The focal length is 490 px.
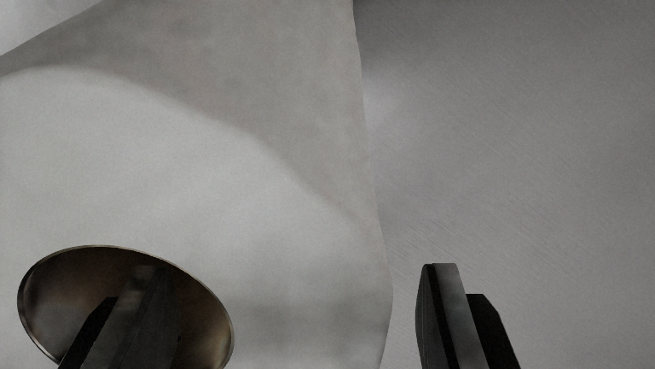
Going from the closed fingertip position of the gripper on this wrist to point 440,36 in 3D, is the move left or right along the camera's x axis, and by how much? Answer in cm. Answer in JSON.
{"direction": "right", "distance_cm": 8.6}

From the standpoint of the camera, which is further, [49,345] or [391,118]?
[391,118]

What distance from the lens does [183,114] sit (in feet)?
0.24

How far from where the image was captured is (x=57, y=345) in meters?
0.11

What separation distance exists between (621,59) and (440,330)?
34.5cm

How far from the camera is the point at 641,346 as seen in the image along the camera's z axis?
51.0cm

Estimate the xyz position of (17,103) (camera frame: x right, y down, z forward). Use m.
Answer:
(-0.046, -0.012, 0.073)

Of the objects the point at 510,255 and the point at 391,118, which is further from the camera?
the point at 510,255

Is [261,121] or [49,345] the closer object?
[261,121]

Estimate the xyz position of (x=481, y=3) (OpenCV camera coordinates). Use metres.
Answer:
(0.104, -0.122, 0.333)

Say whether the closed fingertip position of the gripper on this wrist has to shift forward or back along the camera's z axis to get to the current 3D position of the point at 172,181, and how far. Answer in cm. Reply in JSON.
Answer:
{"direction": "back", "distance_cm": 3.5}

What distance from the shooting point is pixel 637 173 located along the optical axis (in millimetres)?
401

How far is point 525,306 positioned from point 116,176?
1.566 feet

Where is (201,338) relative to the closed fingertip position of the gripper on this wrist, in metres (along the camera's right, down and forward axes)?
(-0.024, 0.016, 0.004)

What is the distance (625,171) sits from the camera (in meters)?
0.40

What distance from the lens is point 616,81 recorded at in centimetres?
36.0

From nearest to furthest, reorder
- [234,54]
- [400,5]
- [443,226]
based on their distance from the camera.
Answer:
[234,54]
[400,5]
[443,226]

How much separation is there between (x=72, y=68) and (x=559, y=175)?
1.319ft

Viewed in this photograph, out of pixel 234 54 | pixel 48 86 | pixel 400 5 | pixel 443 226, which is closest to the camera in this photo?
pixel 48 86

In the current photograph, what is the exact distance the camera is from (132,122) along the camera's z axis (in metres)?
0.07

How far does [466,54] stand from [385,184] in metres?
0.12

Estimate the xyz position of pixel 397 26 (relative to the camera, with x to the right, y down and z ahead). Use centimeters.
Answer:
(4.9, -10.9, 34.1)

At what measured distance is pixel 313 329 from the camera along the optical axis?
0.321 ft

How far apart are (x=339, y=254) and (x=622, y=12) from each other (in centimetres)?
34.3

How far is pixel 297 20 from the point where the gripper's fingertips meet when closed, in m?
0.07

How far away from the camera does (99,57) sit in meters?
0.07

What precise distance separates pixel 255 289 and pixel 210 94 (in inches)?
1.47
